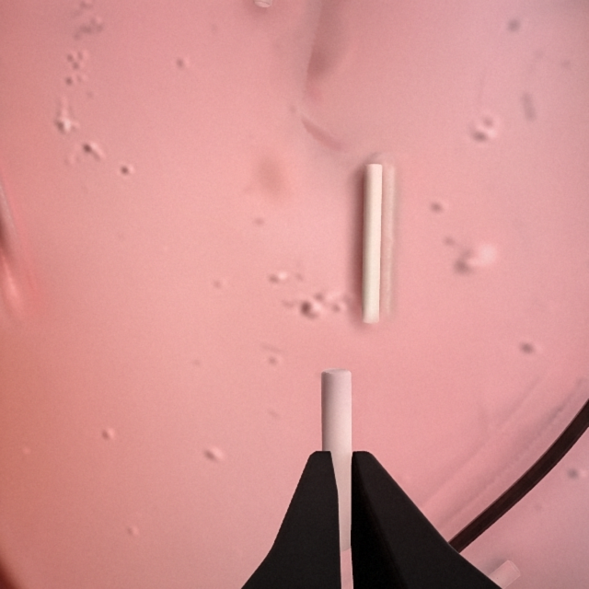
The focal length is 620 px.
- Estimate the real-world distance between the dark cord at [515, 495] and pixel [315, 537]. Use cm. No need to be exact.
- 12 centimetres.
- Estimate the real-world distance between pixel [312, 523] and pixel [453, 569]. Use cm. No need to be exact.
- 2 centimetres.
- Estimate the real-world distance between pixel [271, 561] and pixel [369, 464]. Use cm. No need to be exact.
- 3 centimetres.
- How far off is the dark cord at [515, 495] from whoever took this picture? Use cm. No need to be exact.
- 17 centimetres.
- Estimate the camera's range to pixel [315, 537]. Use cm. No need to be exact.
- 7 centimetres.
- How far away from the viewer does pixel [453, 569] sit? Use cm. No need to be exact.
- 6 centimetres.
